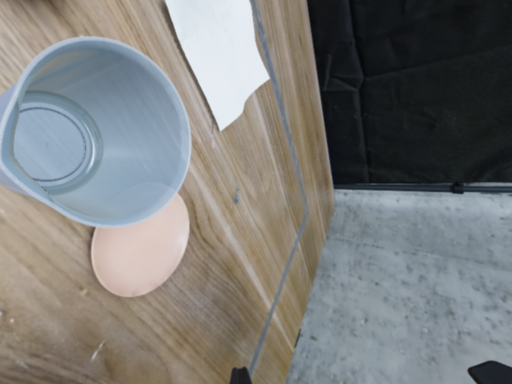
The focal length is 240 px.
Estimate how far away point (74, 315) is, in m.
0.18
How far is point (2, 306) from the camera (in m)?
0.14
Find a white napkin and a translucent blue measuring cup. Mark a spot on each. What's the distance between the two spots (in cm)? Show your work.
White napkin: pixel (210, 7), depth ≈ 26.6 cm
Translucent blue measuring cup: pixel (108, 102), depth ≈ 14.8 cm
Gap in the image plane ≈ 15.4 cm
Depth gap = 26.6 - 14.8 = 11.8 cm
Distance = sqrt(gap in the image plane^2 + depth gap^2) = sqrt(15.4^2 + 11.8^2) = 19.4 cm
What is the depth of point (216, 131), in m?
0.30
